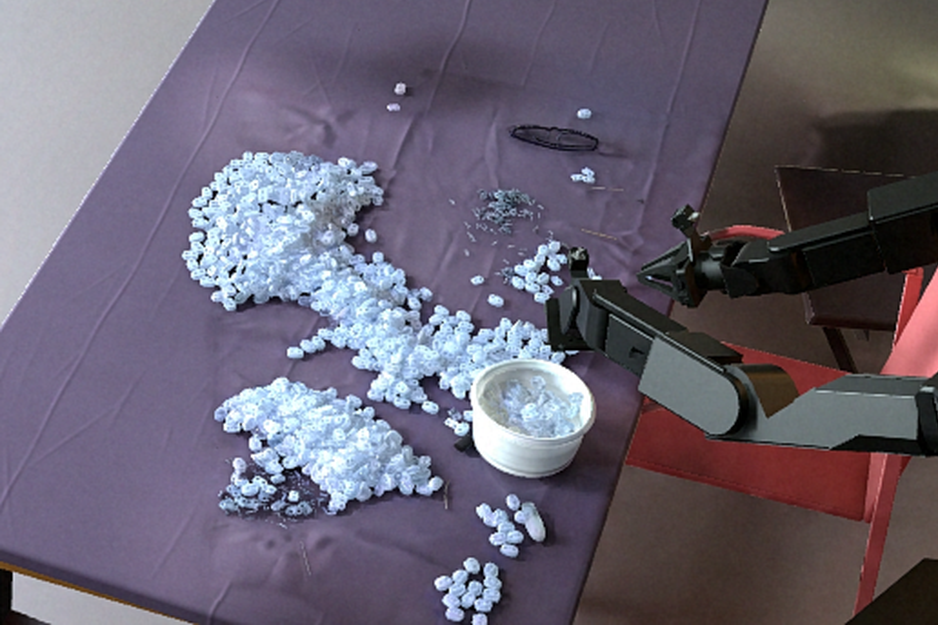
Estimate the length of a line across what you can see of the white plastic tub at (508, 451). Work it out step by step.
Actual size: about 16.2 cm
Edge pixels: (472, 417), (594, 417)
Size in the image = 594 - 472 = 122 px
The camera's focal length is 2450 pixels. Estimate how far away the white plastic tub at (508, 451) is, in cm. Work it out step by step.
Depth = focal length * actual size / size in the image = 2450 * 16.2 / 122 = 325.3 cm
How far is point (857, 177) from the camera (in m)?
4.241
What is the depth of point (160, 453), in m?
3.181
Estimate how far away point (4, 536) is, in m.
3.028
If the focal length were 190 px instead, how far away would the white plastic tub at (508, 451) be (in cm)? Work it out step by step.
Depth = focal length * actual size / size in the image = 190 * 16.2 / 122 = 25.2 cm
